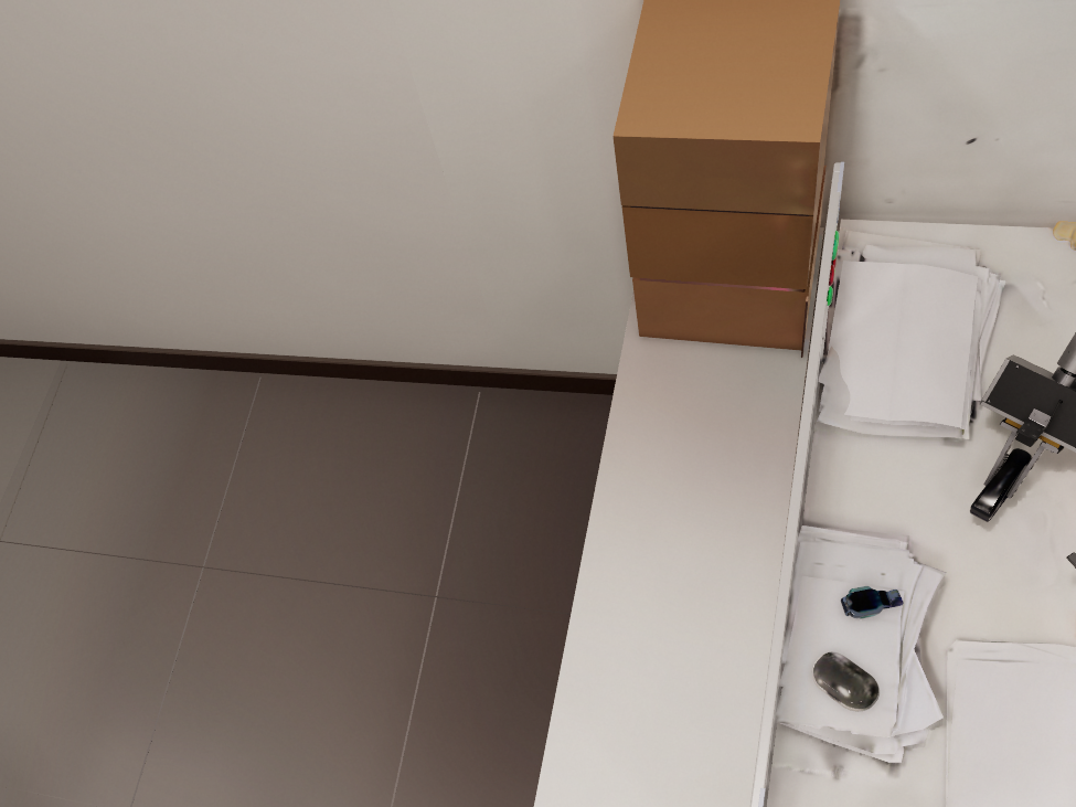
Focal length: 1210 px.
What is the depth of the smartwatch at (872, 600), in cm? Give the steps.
True span ≈ 8.9 cm
Opposite edges: (842, 607), (900, 594)
Span in pixels = √((900 − 842)² + (607 − 594)²) = 59 px
Distance = focal length × true span / span in pixels = 1210 × 8.9 / 59 = 182.5 cm
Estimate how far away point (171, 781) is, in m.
2.752
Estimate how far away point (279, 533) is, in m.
2.982
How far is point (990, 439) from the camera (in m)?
1.920
